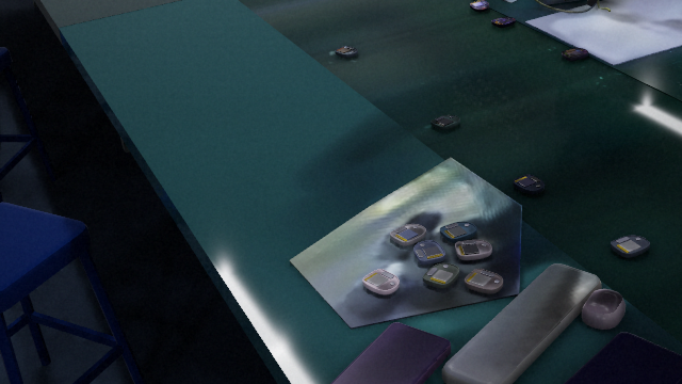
**For this image, determine the depth of the pale pink electronic module at pixel (390,284). Use a full sentence.**
Seen from the camera, the pale pink electronic module at pixel (390,284) lies at a depth of 1.11 meters.

**I'd like the distance from the camera to pixel (201,380). Use a full sentence.**
Seen from the camera, pixel (201,380) lies at a depth of 2.16 meters.

**Which one is closer to the lens, pixel (512,91) or pixel (78,362), in this image? Use a full sentence.**
Between pixel (512,91) and pixel (78,362), the one closer to the camera is pixel (512,91).

**How far does the camera sit from pixel (177,259)? Use a full sentence.**
The distance between the lens and pixel (177,259) is 2.60 meters.

**Seen from the camera, which is farther off, pixel (491,29) or pixel (651,192)? Use a full sentence.**
Of pixel (491,29) and pixel (651,192), the more distant from the viewpoint is pixel (491,29).

**How far off is pixel (177,259) from the pale pink electronic module at pixel (390,284)? Use a full sentence.**
distance from the pale pink electronic module at pixel (390,284) to pixel (177,259) is roughly 1.57 meters

**How far into the scene is pixel (416,77), counting from the camera? Use a full sentence.**
In this image, the depth of pixel (416,77) is roughly 1.68 meters.

**What distance is there between pixel (512,91) and pixel (416,77)? Use a full sentence.**
From pixel (512,91) to pixel (416,77) it is 0.18 meters.

